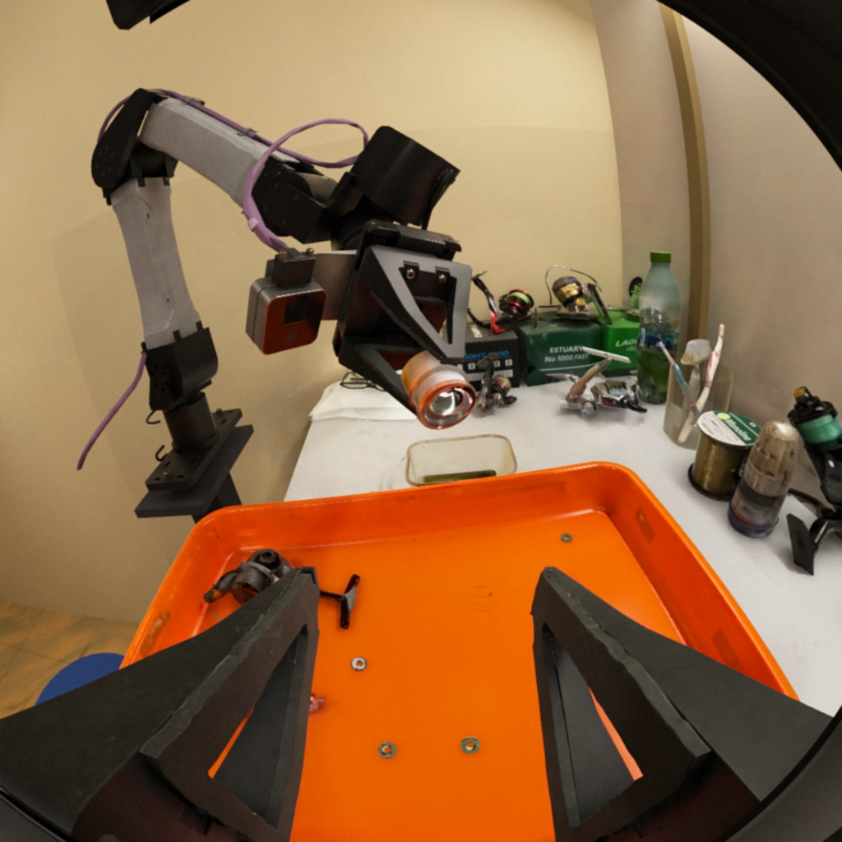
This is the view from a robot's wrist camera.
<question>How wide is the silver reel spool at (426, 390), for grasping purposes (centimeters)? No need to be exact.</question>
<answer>Approx. 3 centimeters</answer>
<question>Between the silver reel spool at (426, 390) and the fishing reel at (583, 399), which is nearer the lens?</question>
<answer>The silver reel spool</answer>
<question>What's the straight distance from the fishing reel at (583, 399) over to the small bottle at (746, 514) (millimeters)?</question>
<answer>Approx. 285 millimeters</answer>
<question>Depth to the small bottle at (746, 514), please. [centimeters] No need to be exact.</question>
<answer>Approx. 28 centimeters</answer>
